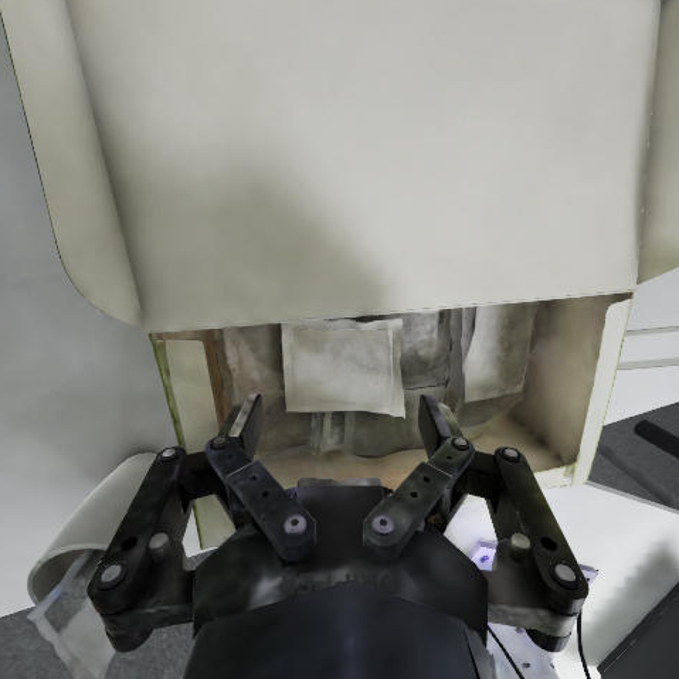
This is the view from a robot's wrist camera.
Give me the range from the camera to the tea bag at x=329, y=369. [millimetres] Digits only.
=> 219
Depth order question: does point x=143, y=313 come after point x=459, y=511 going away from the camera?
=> nope
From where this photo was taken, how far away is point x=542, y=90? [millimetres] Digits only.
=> 150
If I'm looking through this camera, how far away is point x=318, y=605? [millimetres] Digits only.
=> 67
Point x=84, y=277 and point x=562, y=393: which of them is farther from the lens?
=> point x=562, y=393
